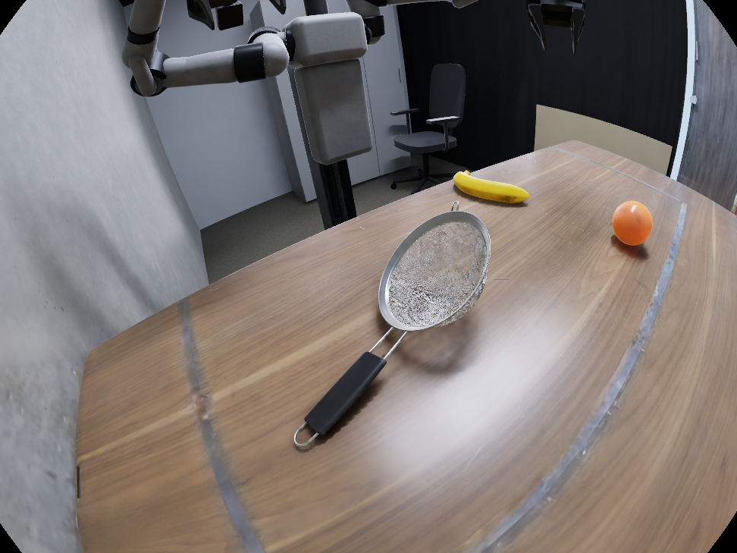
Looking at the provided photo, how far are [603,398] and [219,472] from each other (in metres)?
0.369

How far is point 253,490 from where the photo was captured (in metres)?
0.201

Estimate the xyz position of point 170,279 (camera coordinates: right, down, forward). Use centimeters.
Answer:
(-82.2, 1.1, 106.8)

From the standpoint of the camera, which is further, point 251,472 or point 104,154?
point 104,154

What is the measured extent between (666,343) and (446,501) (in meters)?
0.315

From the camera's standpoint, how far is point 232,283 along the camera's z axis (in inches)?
17.14

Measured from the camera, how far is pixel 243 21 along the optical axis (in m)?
0.331

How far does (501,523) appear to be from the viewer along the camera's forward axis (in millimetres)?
157

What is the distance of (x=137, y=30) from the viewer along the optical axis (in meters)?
0.281

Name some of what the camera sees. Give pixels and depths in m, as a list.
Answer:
- orange (626, 218): 0.341 m
- silver sieve (361, 373): 0.261 m
- yellow banana (459, 180): 0.548 m

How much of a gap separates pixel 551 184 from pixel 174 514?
81.7 cm

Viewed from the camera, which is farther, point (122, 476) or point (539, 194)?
point (539, 194)

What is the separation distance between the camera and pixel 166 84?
0.437 meters

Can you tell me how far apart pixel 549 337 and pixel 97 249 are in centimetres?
89.3

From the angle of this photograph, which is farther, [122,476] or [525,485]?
[122,476]

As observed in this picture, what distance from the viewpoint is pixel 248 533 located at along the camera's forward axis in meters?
0.169

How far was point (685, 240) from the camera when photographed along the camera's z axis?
1.170 feet

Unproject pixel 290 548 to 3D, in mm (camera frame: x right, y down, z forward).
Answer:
(-60, 209, 161)
